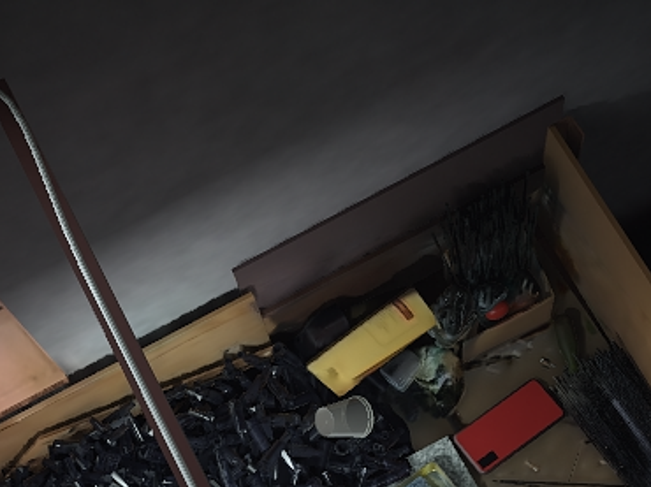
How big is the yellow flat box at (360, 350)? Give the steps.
True size: about 20.1 cm
Endpoints: (321, 381), (424, 302)
Size in pixels = sqrt((424 - 321)^2 + (381 - 302)^2) = 130 px
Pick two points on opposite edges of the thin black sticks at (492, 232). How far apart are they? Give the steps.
True size: about 14.0 cm
Endpoints: (448, 251), (538, 214)
Size in pixels = sqrt((538 - 448)^2 + (251 - 214)^2) = 97 px
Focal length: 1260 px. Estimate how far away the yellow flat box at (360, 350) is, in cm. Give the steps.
Depth = focal length * true size / size in pixels = 1260 * 20.1 / 130 = 194.8 cm
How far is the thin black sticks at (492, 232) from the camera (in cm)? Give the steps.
Depth = focal length * true size / size in pixels = 1260 * 14.0 / 97 = 181.9 cm
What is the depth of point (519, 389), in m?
2.01
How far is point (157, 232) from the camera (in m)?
1.61
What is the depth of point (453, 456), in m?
1.98
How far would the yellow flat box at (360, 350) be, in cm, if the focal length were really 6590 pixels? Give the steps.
Depth = focal length * true size / size in pixels = 6590 * 20.1 / 130 = 1018.9 cm
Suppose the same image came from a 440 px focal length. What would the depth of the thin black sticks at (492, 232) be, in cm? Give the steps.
Depth = focal length * true size / size in pixels = 440 * 14.0 / 97 = 63.5 cm
